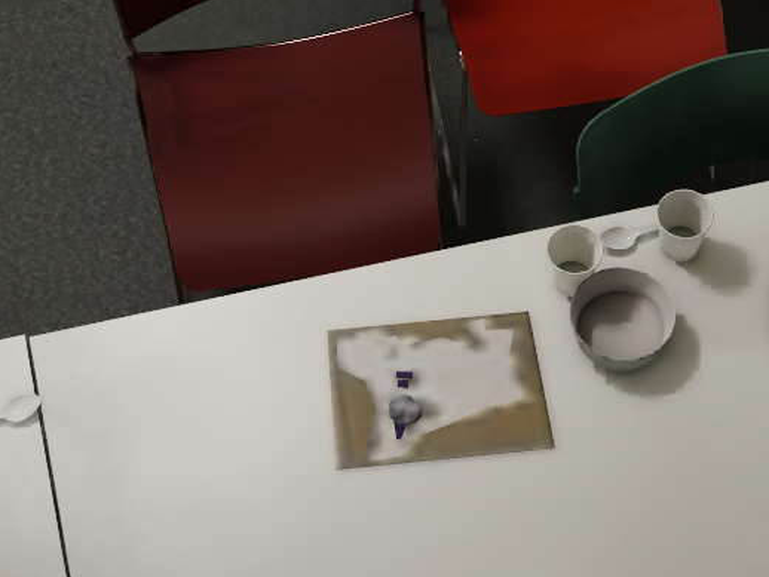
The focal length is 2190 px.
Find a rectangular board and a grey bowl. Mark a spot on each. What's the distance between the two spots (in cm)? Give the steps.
Rectangular board: pixel (495, 387), depth: about 301.2 cm
Grey bowl: pixel (616, 328), depth: about 304.4 cm
Difference across the image: about 18.9 cm
Depth difference = 304.4 - 301.2 = 3.2 cm
Straight-line distance = sqrt(difference across the image^2 + depth difference^2) = sqrt(18.9^2 + 3.2^2) = 19.2 cm
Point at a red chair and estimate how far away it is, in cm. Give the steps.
Location: (288, 177)
Edges: (136, 103), (427, 41)
Apparent size = sqrt((427 - 136)^2 + (103 - 41)^2) = 298 px
Real size: about 48.7 cm
Distance = focal length * real size / apparent size = 2190 * 48.7 / 298 = 357.9 cm
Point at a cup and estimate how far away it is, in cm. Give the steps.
Location: (682, 232)
Edges: (685, 189), (685, 260)
Apparent size = 260 - 189 = 71 px
Real size: about 10.3 cm
Distance = focal length * real size / apparent size = 2190 * 10.3 / 71 = 317.7 cm
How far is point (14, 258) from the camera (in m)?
3.956
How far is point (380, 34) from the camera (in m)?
3.634
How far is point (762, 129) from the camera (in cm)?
334.4
